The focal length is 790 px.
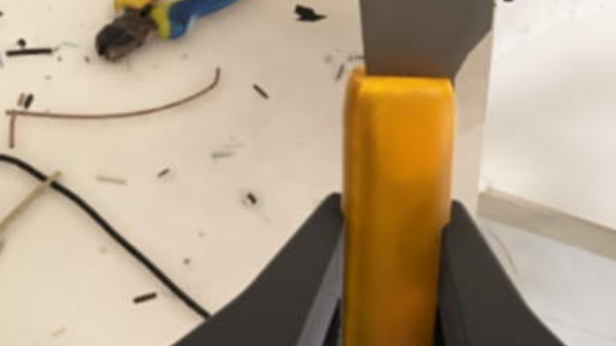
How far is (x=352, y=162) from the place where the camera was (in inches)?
3.79

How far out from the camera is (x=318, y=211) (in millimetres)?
104

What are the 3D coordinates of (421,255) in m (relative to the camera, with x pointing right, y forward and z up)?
(0.015, 0.101, -0.011)

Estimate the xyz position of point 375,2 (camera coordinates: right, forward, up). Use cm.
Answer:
(0.8, 8.9, 2.0)

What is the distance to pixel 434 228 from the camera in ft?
0.324

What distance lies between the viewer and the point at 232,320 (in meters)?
0.076

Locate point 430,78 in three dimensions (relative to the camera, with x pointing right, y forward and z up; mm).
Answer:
(15, 93, 11)

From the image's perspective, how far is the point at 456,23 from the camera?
89 mm

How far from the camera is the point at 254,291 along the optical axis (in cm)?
8.1

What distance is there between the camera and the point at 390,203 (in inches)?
3.82

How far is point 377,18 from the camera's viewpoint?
0.090 metres

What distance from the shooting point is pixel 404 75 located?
0.093 meters

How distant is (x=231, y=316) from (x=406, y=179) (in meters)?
0.029
